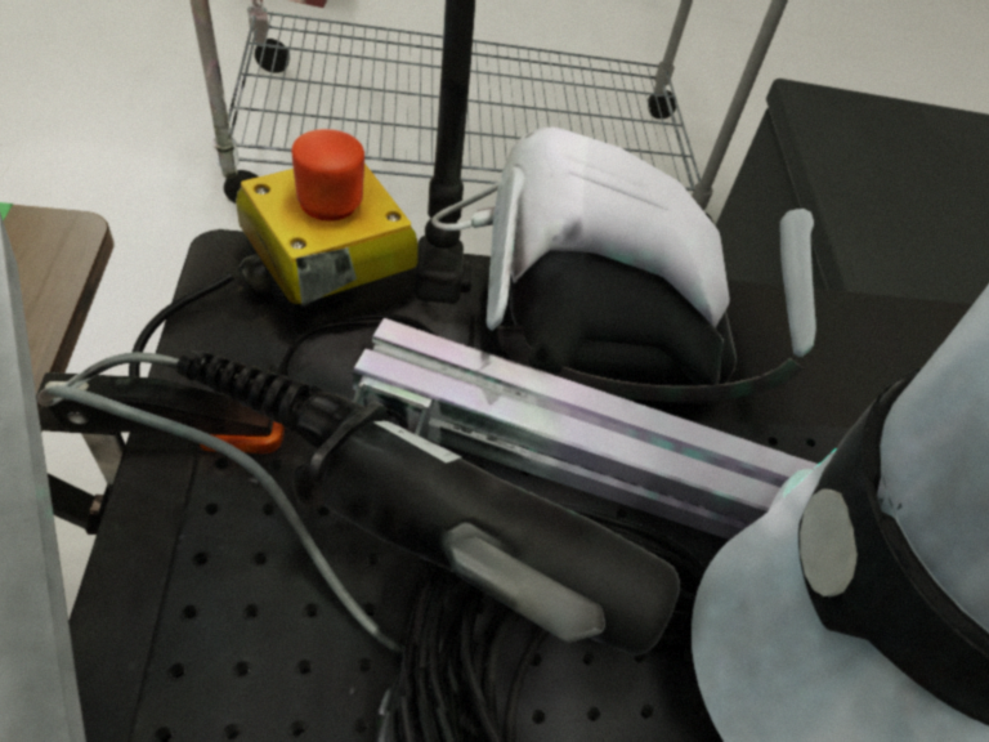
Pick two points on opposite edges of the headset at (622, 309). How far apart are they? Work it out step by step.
Physical size ≈ 17.0 cm
Edge pixels: (517, 141), (680, 403)
Size in pixels = √((680 - 517)² + (403 - 141)²) = 309 px
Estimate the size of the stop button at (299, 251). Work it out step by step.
Physical size ≈ 9.8 cm
Edge pixels: (246, 285), (390, 195)
Size in pixels = √((390 - 246)² + (285 - 195)²) = 170 px
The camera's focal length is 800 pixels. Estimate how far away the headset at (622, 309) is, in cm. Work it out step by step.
Distance = focal length × physical size / size in pixels = 800 × 17.0 / 309 = 44.0 cm
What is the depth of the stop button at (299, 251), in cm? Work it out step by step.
Distance = focal length × physical size / size in pixels = 800 × 9.8 / 170 = 46.1 cm
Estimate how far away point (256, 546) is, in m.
0.377
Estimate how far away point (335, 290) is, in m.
0.458
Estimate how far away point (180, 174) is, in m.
1.492
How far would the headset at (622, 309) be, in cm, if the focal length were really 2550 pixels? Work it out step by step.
Distance = focal length × physical size / size in pixels = 2550 × 17.0 / 309 = 140.3 cm
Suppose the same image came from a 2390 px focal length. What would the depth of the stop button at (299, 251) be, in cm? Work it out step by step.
Distance = focal length × physical size / size in pixels = 2390 × 9.8 / 170 = 137.8 cm
